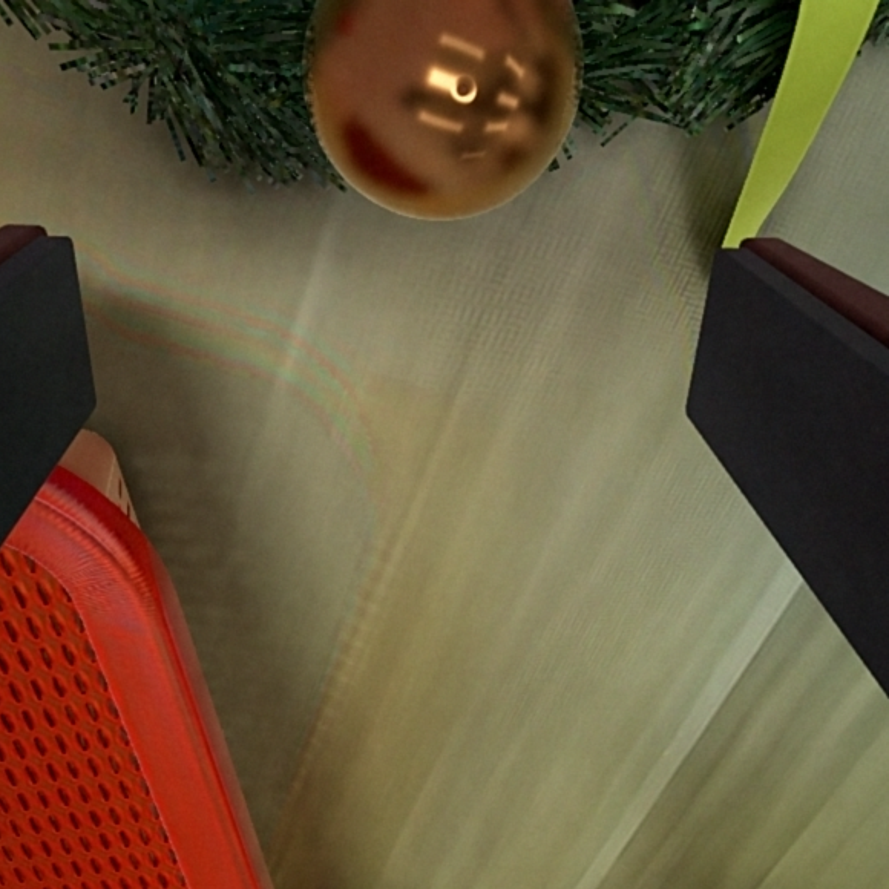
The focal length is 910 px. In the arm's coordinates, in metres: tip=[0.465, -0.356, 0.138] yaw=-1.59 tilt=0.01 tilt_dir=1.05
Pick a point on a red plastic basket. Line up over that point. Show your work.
Red plastic basket: pixel (121, 577)
Where the gripper would land: (391, 204)
Error right in the image: about -0.045 m
Error up in the image: about -0.056 m
Image right, in the arm's axes = (cos(yaw), sin(yaw)) = (cos(-1.59), sin(-1.59)) = (-0.019, -1.000)
Image up, in the arm's axes = (-sin(yaw), cos(yaw)) = (1.000, -0.019)
Move = error right * image right + error up * image up = -0.045 * (-0.019, -1.000) + (-0.056) * (1.000, -0.019) = (-0.055, 0.046) m
Target = tip + move = (0.465, -0.356) + (-0.055, 0.046) = (0.410, -0.310) m
Length of the move = sqrt((-0.055)^2 + 0.046^2) = 0.072 m
Lined up before moving (within 0.02 m)? 0.072 >= 0.02, so no
